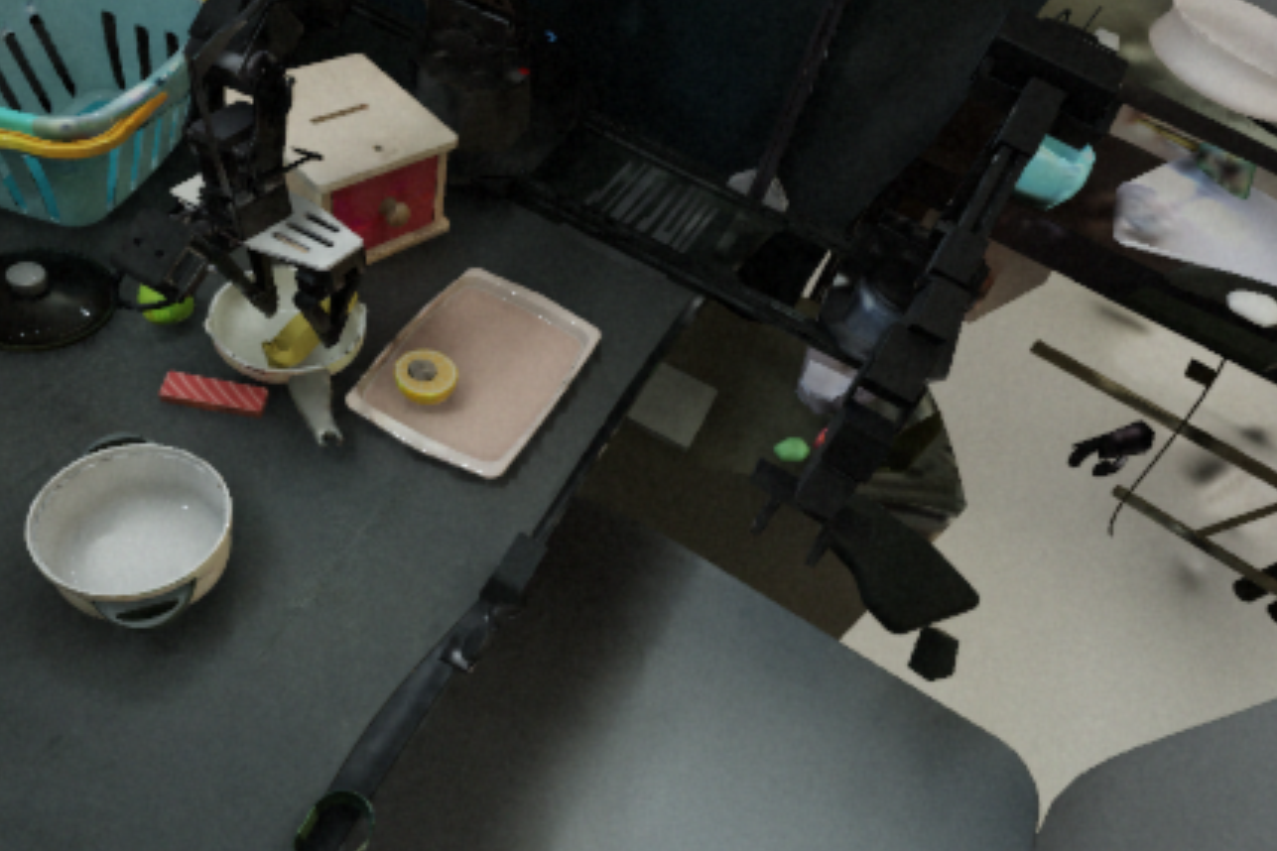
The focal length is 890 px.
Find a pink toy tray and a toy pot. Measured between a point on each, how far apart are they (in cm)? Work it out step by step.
Pink toy tray: pixel (480, 421), depth ≈ 77.0 cm
Toy pot: pixel (123, 537), depth ≈ 62.5 cm
Difference in the image plane ≈ 23.7 cm
Depth difference = 77.0 - 62.5 = 14.5 cm
Total distance = sqrt(difference in the image plane^2 + depth difference^2) = sqrt(23.7^2 + 14.5^2) = 27.8 cm
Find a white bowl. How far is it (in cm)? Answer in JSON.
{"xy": [1275, 55], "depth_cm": 116.7}
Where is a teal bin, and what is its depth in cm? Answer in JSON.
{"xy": [22, 168], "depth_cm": 71.8}
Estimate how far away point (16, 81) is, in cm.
80.1
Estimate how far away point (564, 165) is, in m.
1.03
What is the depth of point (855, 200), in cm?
107.5
